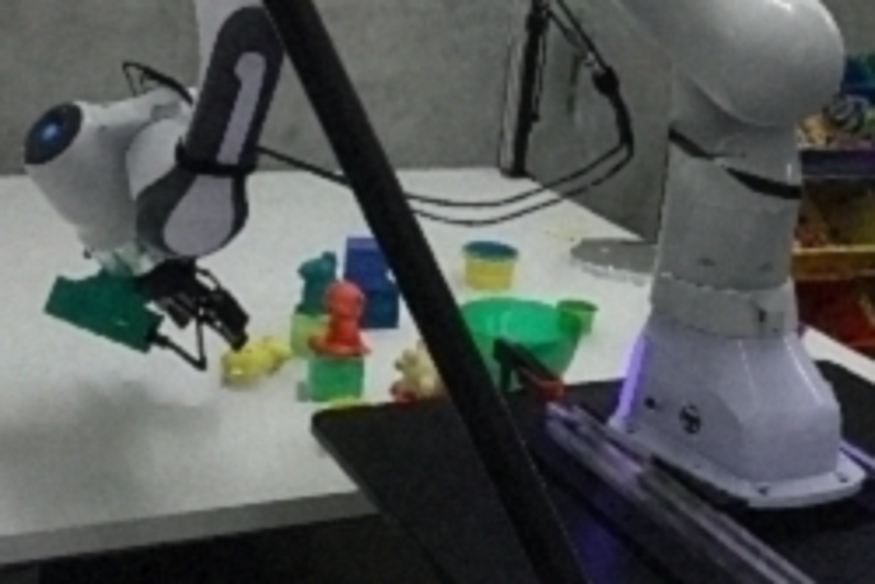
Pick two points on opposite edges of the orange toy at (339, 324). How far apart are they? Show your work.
Physical span ~ 7.7 cm
Opposite edges: (339, 284), (339, 355)
Span in pixels = 355 - 284 = 71 px
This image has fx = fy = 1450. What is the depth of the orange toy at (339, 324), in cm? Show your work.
Depth = focal length * physical span / span in pixels = 1450 * 7.7 / 71 = 157.3 cm
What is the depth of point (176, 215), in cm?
126.8
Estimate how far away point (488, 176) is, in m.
2.73
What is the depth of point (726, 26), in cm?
107.4
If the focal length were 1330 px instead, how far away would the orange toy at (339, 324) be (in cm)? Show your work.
Depth = focal length * physical span / span in pixels = 1330 * 7.7 / 71 = 144.2 cm
